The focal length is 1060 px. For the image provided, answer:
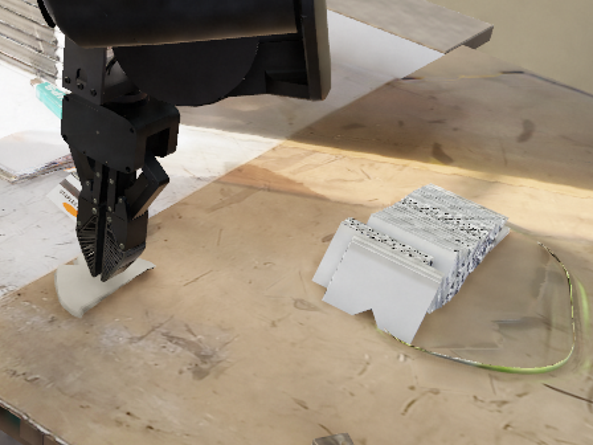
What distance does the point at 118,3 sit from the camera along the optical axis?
0.466 metres

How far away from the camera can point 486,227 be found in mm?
1068

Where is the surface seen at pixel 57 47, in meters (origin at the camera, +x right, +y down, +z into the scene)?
(-0.278, -0.204, 1.238)

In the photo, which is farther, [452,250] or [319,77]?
[452,250]

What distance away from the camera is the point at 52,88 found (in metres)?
1.233

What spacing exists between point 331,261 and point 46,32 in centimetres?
47.1

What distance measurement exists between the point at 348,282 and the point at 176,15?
1.769 ft

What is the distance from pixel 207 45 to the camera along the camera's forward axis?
55.2 centimetres

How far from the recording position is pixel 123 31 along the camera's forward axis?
47.9cm

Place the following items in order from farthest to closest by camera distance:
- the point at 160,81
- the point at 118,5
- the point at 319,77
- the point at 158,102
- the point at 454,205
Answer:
the point at 454,205 > the point at 158,102 > the point at 160,81 > the point at 319,77 > the point at 118,5

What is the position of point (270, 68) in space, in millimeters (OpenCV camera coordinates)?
(-14, -82, 569)

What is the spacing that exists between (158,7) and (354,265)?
544mm

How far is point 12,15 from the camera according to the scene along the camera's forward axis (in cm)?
125.4

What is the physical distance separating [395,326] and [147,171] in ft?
0.886

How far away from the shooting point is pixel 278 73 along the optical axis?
568 millimetres

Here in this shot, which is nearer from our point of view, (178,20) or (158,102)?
(178,20)

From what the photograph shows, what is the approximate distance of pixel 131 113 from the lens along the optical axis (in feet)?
2.710

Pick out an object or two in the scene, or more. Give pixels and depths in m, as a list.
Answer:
- thin curved strand (543, 371): 0.943 m
